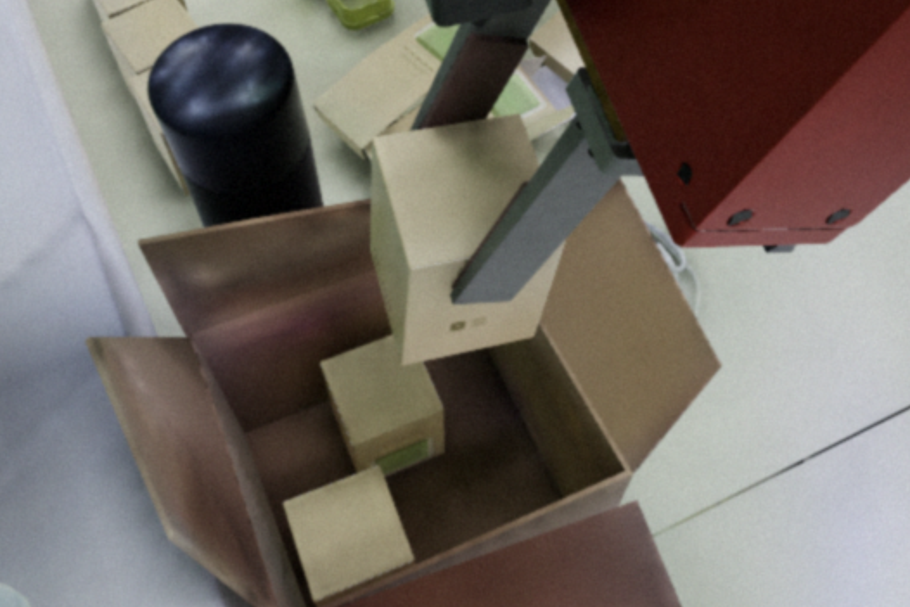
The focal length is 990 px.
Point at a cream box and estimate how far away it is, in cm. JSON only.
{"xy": [369, 379], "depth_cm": 50.2}
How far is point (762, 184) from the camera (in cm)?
17.5
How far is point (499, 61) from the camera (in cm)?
29.5
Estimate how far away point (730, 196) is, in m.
0.175
